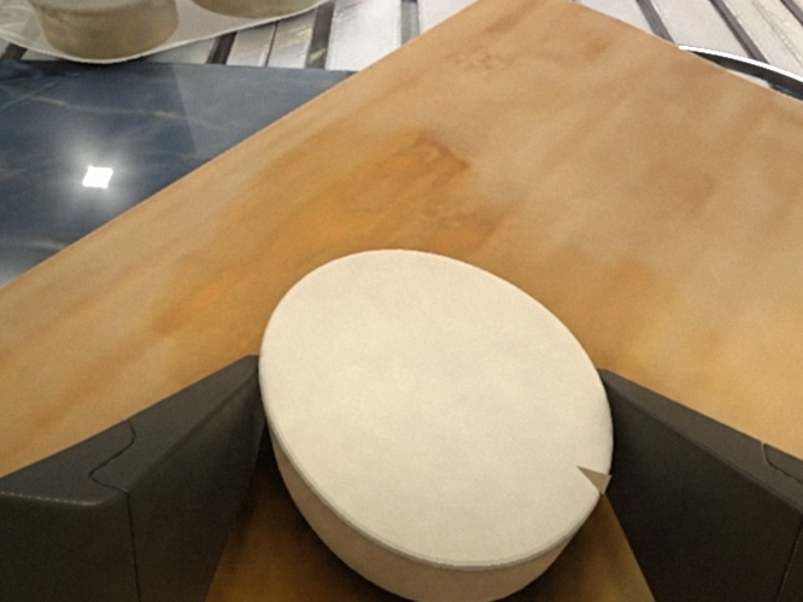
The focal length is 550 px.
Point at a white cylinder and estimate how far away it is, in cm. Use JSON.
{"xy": [468, 380], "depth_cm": 9.7}
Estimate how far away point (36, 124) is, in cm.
19.1
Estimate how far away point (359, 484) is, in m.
0.084
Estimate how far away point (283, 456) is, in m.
0.089
